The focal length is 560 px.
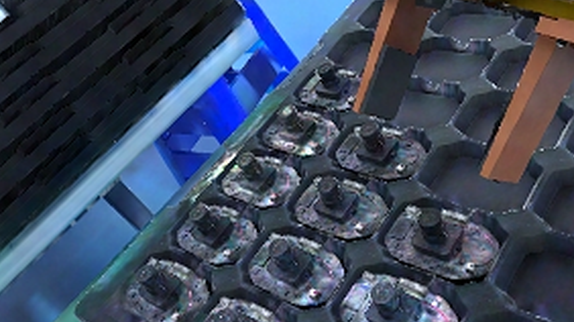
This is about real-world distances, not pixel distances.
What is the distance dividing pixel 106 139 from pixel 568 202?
46.7cm

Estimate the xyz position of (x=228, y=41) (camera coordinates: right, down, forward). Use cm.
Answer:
(-6.5, -13.9, 67.8)

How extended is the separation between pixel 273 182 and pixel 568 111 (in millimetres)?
209

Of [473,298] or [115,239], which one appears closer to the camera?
[473,298]

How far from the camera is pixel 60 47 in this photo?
577mm

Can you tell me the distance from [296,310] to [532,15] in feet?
0.669

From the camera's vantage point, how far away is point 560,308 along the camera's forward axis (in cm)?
27.0

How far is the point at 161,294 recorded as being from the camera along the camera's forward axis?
37.8cm

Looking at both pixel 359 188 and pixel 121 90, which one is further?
pixel 121 90

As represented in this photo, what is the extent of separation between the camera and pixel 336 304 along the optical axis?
0.321m

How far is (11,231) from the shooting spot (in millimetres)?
576

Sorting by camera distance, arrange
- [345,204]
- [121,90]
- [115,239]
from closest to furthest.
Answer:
1. [345,204]
2. [121,90]
3. [115,239]

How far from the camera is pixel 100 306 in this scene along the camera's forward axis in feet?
1.313

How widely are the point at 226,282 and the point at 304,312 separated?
0.211 feet

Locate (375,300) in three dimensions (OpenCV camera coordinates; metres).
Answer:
(0.046, 0.072, 0.285)

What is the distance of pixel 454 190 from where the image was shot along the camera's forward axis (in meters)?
0.351

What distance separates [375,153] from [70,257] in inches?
63.35

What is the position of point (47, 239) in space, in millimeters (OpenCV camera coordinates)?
(-232, 79, 592)

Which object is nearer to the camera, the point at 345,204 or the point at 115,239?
the point at 345,204

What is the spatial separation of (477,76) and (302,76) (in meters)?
0.153

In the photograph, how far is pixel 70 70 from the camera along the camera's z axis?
23.08 inches

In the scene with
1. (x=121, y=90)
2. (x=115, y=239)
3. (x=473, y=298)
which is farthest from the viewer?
(x=115, y=239)

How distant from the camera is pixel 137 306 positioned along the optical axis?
1.277 feet
